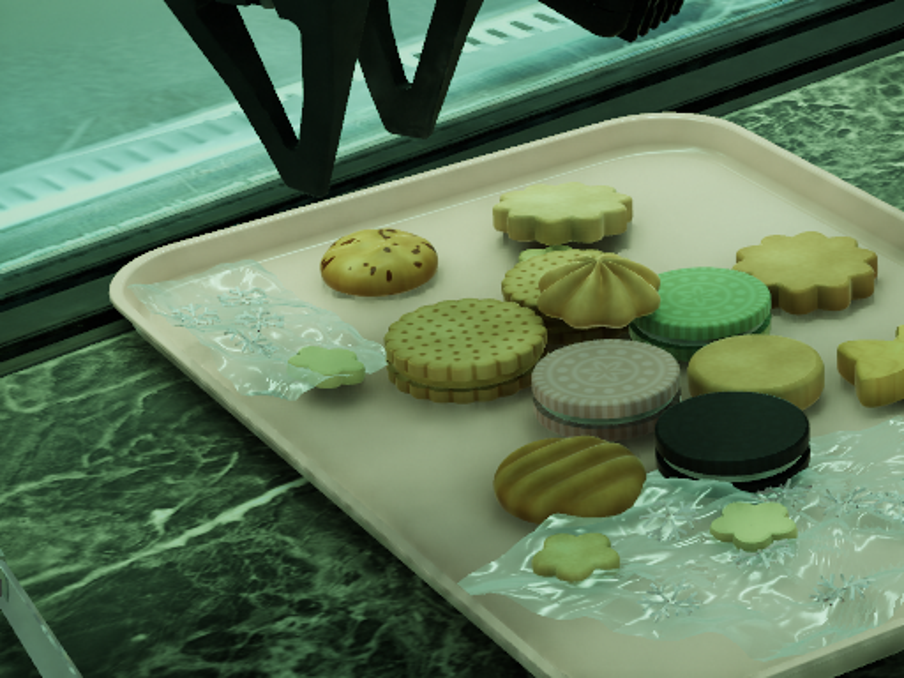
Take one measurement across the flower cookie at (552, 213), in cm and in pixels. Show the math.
True size ≈ 4.3 cm
Endpoints: (492, 217), (631, 209)
Size in pixels = √((631 − 492)² + (217 − 209)²) = 139 px
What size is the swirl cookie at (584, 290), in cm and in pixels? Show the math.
True size ≈ 3.3 cm
Endpoints: (540, 290), (658, 290)
Size in pixels = 658 − 540 = 118 px
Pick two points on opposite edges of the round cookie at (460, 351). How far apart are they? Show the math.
True size ≈ 4.6 cm
Endpoints: (385, 358), (547, 343)
Size in pixels = √((547 − 385)² + (358 − 343)²) = 163 px
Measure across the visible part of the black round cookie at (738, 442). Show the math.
True size ≈ 4.0 cm
Endpoints: (655, 442), (808, 442)
Size in pixels = 808 − 655 = 153 px
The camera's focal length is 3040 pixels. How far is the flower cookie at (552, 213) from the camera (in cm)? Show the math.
Distance from the camera = focal length × true size ÷ size in pixels = 3040 × 4.3 ÷ 139 = 94.0 cm
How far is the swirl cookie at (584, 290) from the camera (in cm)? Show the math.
Distance from the camera = focal length × true size ÷ size in pixels = 3040 × 3.3 ÷ 118 = 85.0 cm
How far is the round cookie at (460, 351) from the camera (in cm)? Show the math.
Distance from the camera = focal length × true size ÷ size in pixels = 3040 × 4.6 ÷ 163 = 85.8 cm
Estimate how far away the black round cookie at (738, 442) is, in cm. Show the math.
Distance from the camera = focal length × true size ÷ size in pixels = 3040 × 4.0 ÷ 153 = 79.5 cm
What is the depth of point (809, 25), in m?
1.111
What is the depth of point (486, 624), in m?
0.718
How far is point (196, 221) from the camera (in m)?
0.976
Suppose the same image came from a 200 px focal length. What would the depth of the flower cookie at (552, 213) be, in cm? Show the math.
Distance from the camera = focal length × true size ÷ size in pixels = 200 × 4.3 ÷ 139 = 6.2 cm
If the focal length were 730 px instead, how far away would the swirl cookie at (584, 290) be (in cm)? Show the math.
Distance from the camera = focal length × true size ÷ size in pixels = 730 × 3.3 ÷ 118 = 20.4 cm
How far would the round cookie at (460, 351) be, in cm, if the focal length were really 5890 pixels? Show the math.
Distance from the camera = focal length × true size ÷ size in pixels = 5890 × 4.6 ÷ 163 = 166.2 cm
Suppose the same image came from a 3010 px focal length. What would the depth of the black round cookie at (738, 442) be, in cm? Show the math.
Distance from the camera = focal length × true size ÷ size in pixels = 3010 × 4.0 ÷ 153 = 78.7 cm
